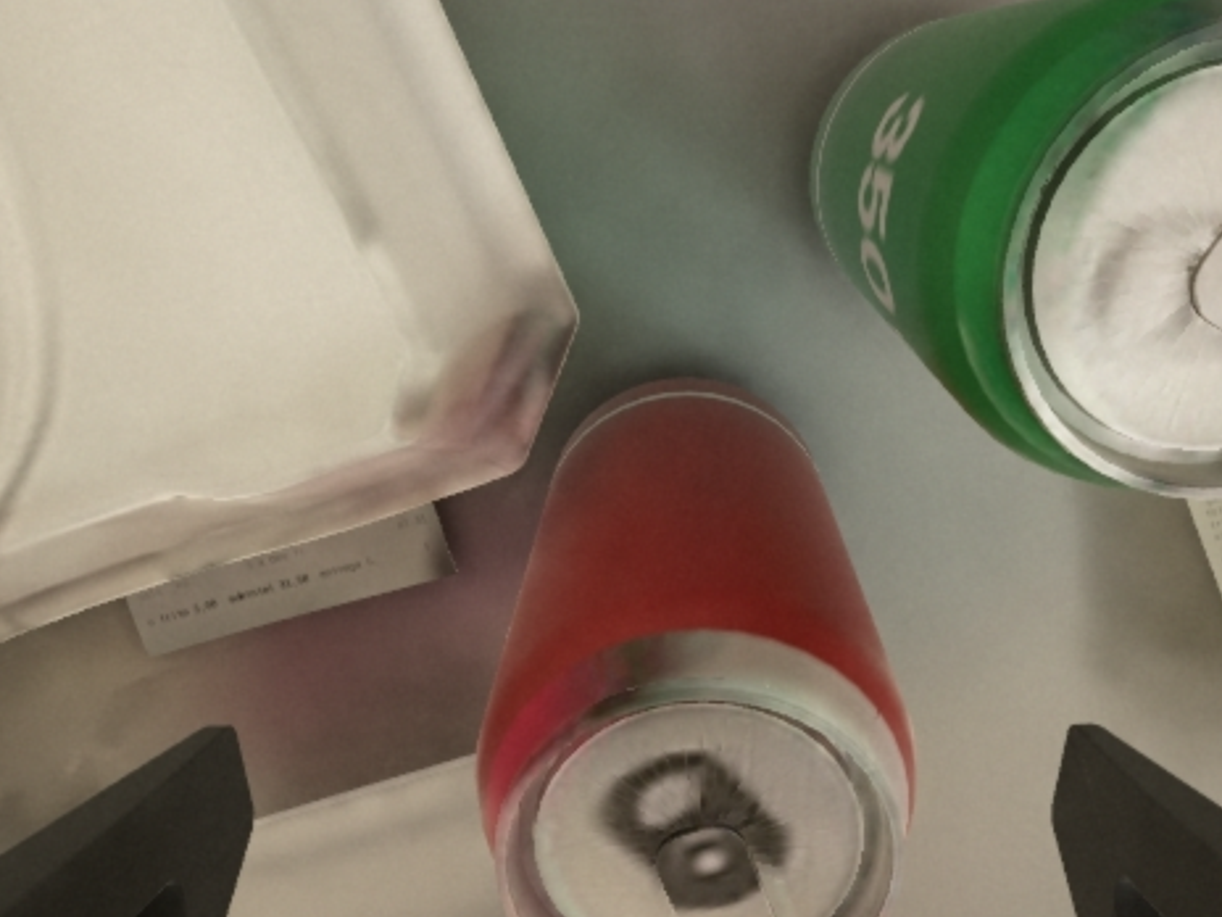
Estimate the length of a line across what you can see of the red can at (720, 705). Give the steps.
Real size ≈ 6.0 cm
Endpoints: (498, 670), (913, 737)
Size in pixels = √((913 - 498)² + (737 - 670)²) = 420 px
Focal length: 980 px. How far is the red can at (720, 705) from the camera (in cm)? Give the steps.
Distance from the camera = focal length × real size / size in pixels = 980 × 6.0 / 420 = 14.0 cm
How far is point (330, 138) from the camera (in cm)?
14.3
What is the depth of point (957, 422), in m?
0.243
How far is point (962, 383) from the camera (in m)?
0.124
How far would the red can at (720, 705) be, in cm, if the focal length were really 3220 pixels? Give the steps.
Distance from the camera = focal length × real size / size in pixels = 3220 × 6.0 / 420 = 46.0 cm
